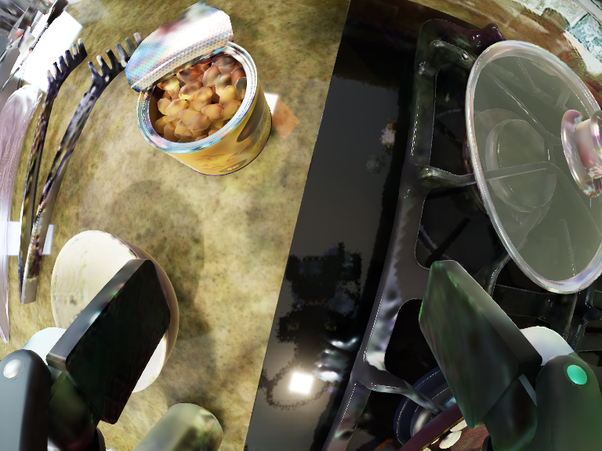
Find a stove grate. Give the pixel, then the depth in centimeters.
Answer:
(369, 377), 14.4 centimeters

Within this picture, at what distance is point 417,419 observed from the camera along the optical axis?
168mm

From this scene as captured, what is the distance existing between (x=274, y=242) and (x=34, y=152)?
293mm

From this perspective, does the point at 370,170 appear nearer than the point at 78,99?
Yes

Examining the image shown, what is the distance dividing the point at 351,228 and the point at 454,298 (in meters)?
0.14

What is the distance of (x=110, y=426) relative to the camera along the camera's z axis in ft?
0.65

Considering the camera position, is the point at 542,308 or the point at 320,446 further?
the point at 320,446

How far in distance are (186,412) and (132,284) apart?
19.6 cm

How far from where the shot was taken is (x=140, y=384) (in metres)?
0.14

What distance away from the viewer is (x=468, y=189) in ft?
0.63

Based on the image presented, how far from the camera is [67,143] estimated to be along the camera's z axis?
7.40 inches

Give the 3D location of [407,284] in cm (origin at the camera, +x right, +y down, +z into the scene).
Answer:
(6.8, 3.8, 16.4)

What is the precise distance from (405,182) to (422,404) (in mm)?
143

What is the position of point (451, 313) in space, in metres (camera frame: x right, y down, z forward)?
(0.034, 0.020, 0.053)

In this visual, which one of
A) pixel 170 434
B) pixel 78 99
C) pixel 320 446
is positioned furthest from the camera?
pixel 78 99

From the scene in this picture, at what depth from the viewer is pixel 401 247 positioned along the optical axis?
165 mm

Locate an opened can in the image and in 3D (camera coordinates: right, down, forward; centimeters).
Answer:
(253,118), at (-2.9, -6.6, 15.8)

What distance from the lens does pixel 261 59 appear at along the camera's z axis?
8.29 inches

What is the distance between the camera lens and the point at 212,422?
18.2cm

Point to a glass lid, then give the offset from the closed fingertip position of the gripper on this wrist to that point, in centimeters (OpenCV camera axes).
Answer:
(529, 185), offset (13.0, -3.8, 4.0)
